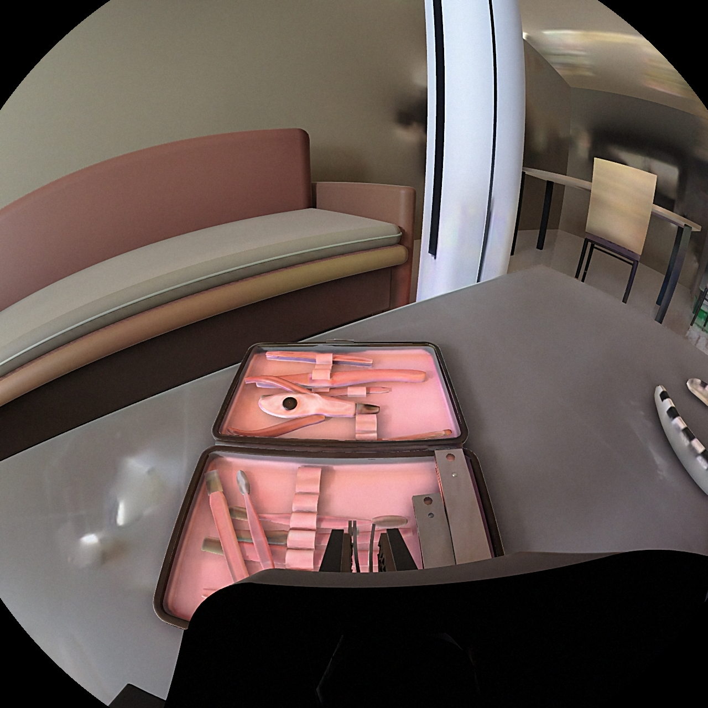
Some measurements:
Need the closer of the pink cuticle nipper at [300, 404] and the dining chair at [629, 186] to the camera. pink cuticle nipper
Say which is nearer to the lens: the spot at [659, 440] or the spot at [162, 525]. spot at [162, 525]
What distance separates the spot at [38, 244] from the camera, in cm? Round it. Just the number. 63
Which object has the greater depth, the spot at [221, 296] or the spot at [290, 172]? spot at [290, 172]
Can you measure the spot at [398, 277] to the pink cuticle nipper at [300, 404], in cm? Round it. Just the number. 95
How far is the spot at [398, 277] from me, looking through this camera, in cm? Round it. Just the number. 106
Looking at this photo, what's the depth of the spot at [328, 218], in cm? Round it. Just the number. 102
